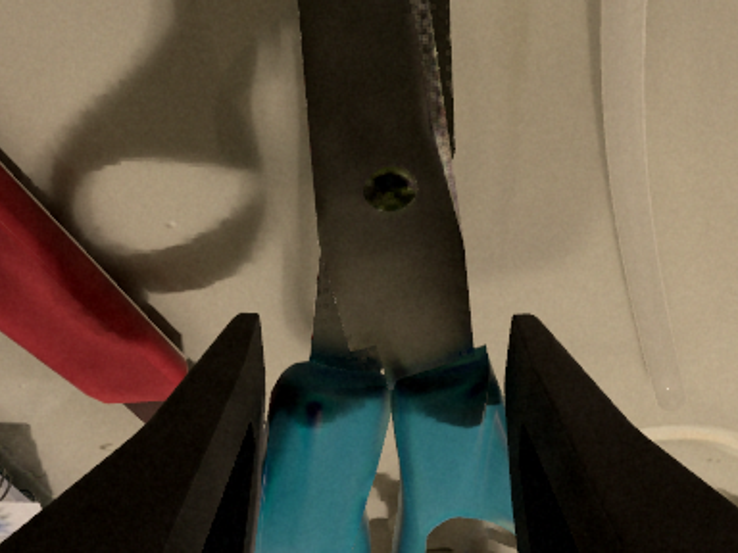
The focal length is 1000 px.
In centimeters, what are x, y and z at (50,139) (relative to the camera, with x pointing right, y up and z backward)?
(-6.2, 2.7, -19.6)

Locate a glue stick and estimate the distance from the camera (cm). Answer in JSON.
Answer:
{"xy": [619, 135], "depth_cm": 18.3}

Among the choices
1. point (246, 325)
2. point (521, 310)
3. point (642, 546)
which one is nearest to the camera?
point (642, 546)

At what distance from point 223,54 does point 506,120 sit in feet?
0.180

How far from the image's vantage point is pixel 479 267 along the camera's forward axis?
21.9 centimetres

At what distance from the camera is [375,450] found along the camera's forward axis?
14.2 centimetres

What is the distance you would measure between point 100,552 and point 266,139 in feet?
0.410

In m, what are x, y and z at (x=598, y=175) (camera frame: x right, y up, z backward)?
(0.046, 0.020, -0.202)

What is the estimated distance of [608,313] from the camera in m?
0.228

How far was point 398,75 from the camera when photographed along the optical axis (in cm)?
10.5

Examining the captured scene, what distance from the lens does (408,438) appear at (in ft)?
0.463

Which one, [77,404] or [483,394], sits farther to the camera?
[77,404]

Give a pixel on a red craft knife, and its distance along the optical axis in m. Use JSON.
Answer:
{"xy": [2, 267], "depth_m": 0.199}

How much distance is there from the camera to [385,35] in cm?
10.2

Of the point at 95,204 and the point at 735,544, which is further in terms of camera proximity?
the point at 95,204

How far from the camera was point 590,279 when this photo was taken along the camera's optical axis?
0.221 m

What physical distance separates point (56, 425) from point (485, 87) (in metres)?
0.142

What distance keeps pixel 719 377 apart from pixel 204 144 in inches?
5.33

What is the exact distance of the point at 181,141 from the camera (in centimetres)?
19.6
